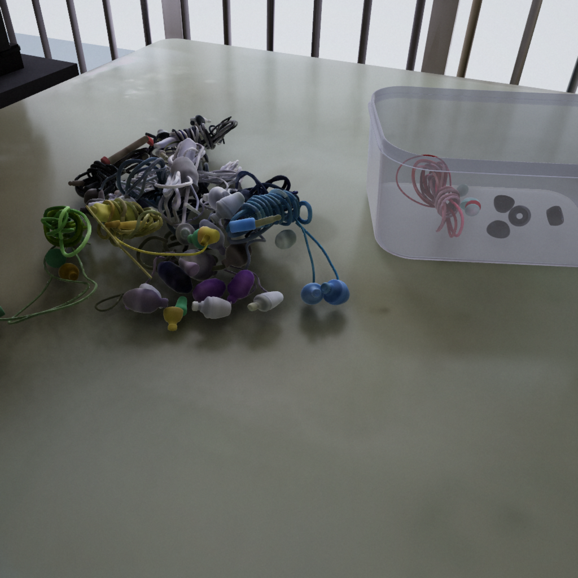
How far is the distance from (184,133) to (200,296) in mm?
182

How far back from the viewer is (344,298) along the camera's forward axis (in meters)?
0.28

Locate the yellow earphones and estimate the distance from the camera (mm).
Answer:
(128, 220), 297 mm

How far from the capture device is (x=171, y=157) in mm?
343

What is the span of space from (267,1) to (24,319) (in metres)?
1.38

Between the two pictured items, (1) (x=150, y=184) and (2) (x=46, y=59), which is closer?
(1) (x=150, y=184)

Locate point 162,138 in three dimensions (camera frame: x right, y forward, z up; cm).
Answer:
(-10.0, 43.3, 11.9)

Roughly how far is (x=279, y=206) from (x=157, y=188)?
0.08m

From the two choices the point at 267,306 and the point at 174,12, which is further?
the point at 174,12

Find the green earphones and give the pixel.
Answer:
(56, 257)

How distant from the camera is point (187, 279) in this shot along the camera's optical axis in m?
0.28

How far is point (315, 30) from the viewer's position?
139.9 centimetres

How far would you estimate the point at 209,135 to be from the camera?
0.42 m

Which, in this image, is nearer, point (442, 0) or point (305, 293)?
point (305, 293)

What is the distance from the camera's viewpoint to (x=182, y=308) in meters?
0.27

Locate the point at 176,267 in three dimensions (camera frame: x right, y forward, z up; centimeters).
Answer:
(-5.8, 28.3, 1.1)

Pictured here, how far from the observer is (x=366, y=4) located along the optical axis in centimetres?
132.2

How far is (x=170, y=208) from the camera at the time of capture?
31.7 centimetres

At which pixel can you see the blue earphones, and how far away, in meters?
(272, 208), 0.302 meters

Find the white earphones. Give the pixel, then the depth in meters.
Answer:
(185, 175), 0.321 meters

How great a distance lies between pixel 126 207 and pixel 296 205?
0.09 metres
